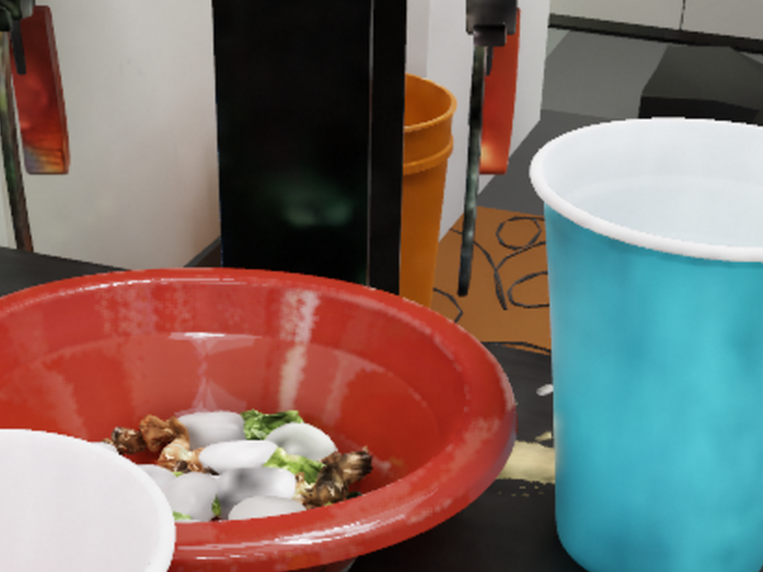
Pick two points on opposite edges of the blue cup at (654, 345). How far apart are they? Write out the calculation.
Actual size ≈ 13.5 cm
Edges: (571, 555), (742, 124)
Size in the image = √((742 − 571)² + (555 − 124)²) = 464 px
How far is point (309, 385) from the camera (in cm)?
47.1
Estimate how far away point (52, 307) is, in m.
0.455
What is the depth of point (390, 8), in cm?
143.6
